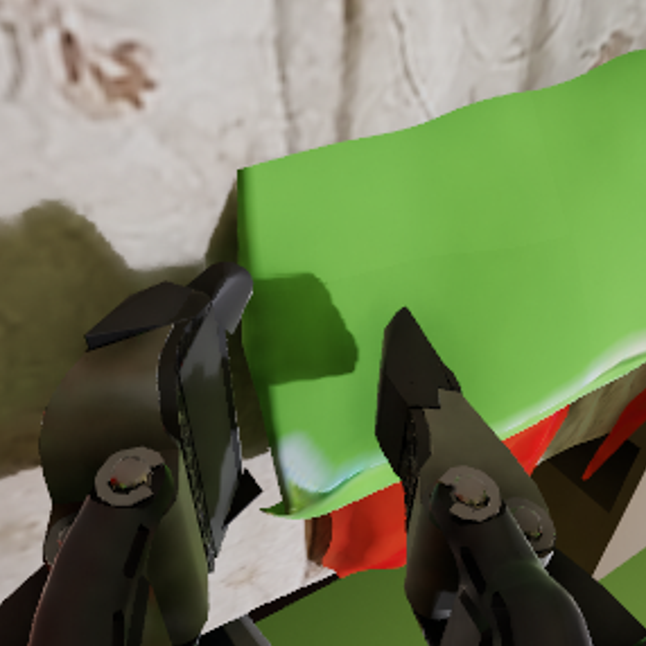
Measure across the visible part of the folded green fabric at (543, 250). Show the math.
Physical size ≈ 9.0 cm
Opposite edges: (497, 95), (586, 392)
Apparent size = √((586 - 497)² + (392 - 95)²) = 310 px
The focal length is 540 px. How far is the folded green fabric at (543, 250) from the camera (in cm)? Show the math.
Distance = focal length × physical size / apparent size = 540 × 9.0 / 310 = 15.7 cm
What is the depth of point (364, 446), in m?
0.139
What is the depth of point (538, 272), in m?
0.147
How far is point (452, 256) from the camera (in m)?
0.142
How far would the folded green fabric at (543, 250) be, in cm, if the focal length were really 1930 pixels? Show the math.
Distance = focal length × physical size / apparent size = 1930 × 9.0 / 310 = 56.0 cm
